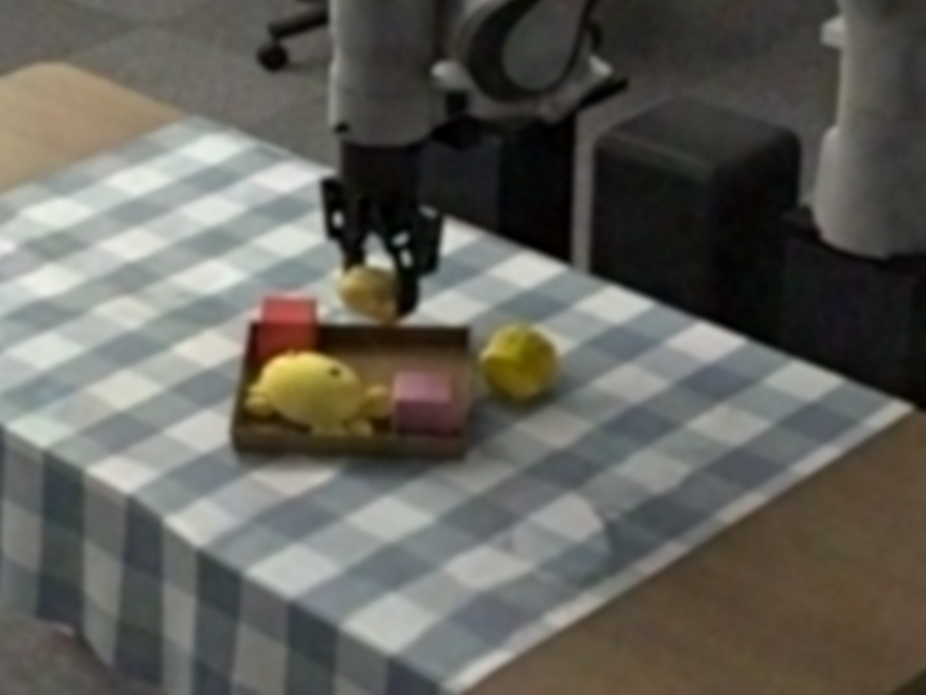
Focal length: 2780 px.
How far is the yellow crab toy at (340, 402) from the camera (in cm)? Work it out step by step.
Physical span ≈ 11.0 cm
Endpoints: (263, 377), (384, 416)
Span in pixels = sqrt((384 - 263)^2 + (416 - 377)^2) = 127 px
Distance = focal length * physical span / span in pixels = 2780 * 11.0 / 127 = 240.8 cm
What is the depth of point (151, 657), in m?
2.360
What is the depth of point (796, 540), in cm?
224.0
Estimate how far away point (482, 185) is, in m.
3.011
